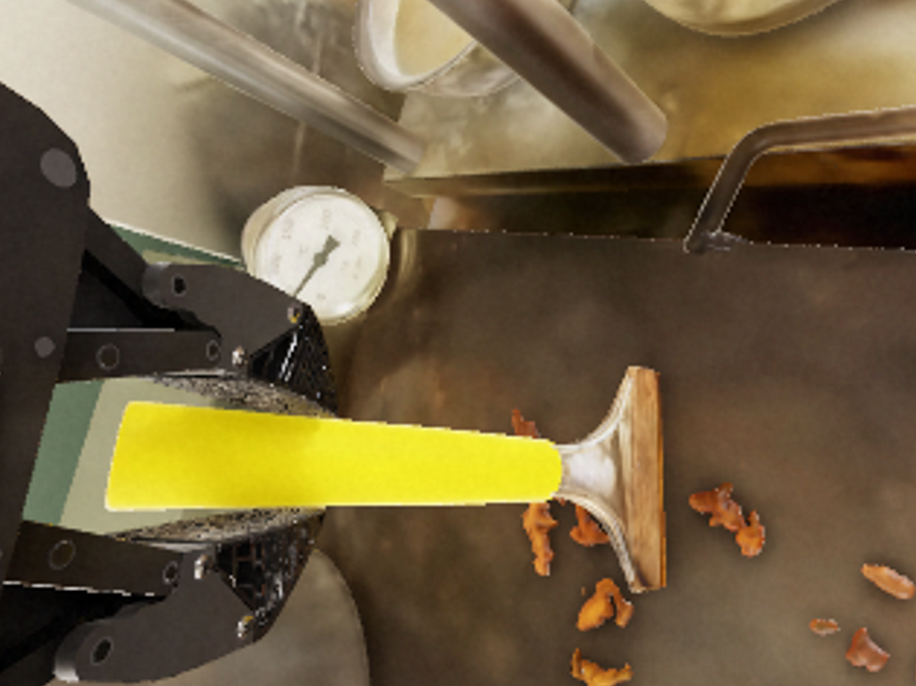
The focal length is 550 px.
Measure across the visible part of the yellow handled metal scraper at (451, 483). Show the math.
Real size ~ 20.0 cm
Endpoints: (108, 492), (662, 478)
Apparent size = sqrt((662 - 108)**2 + (492 - 478)**2) = 554 px
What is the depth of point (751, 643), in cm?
23.0
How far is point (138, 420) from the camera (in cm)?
14.4
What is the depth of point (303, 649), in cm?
34.6
